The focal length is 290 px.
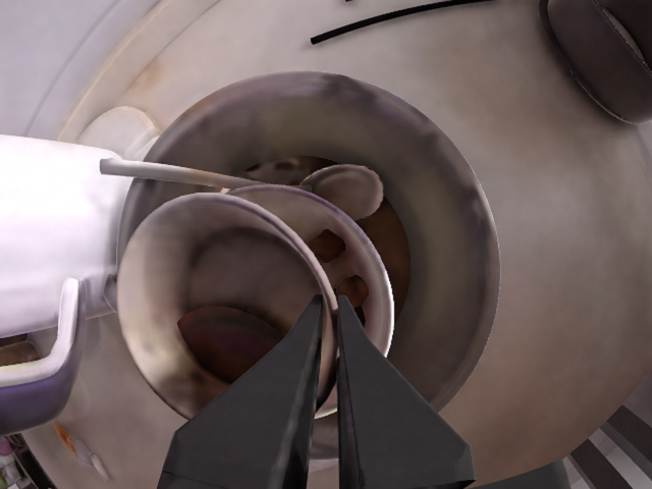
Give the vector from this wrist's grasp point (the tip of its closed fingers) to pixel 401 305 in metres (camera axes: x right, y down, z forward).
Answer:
(0.048, 0.016, 0.071)

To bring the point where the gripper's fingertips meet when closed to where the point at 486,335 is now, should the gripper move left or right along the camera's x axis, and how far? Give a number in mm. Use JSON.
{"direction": "right", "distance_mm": 73}

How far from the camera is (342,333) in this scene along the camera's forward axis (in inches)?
2.99

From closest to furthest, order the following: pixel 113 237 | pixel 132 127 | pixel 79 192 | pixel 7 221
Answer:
pixel 7 221 < pixel 79 192 < pixel 113 237 < pixel 132 127

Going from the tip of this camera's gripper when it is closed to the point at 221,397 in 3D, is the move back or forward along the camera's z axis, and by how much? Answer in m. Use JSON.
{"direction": "back", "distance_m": 0.062}

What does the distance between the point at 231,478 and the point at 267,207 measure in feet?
0.50

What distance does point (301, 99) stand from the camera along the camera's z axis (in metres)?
0.14

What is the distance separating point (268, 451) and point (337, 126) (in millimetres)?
154

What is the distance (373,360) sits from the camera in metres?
0.06

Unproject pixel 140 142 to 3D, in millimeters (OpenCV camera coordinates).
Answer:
(-161, -89, 202)

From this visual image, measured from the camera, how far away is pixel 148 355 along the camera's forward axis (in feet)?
0.39

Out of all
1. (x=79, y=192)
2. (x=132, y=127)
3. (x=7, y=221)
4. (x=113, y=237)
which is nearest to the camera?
(x=7, y=221)

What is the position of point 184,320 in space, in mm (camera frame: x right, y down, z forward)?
(-79, 43, 145)

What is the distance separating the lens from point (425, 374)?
0.441ft

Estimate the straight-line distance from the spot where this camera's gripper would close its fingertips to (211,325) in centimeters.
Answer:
7.3

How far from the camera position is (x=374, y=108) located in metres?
0.12

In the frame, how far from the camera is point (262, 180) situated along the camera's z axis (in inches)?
7.66

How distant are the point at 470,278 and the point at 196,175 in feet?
0.50

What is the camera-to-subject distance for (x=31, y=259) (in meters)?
0.10

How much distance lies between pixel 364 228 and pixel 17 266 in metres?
0.22

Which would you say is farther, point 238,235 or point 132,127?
point 132,127

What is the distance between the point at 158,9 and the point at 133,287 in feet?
0.85

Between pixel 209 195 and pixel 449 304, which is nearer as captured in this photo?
pixel 209 195

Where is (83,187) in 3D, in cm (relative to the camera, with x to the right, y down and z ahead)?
(-16.4, -3.8, 14.3)

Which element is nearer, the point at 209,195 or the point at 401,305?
the point at 209,195

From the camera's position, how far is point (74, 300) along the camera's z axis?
123 mm
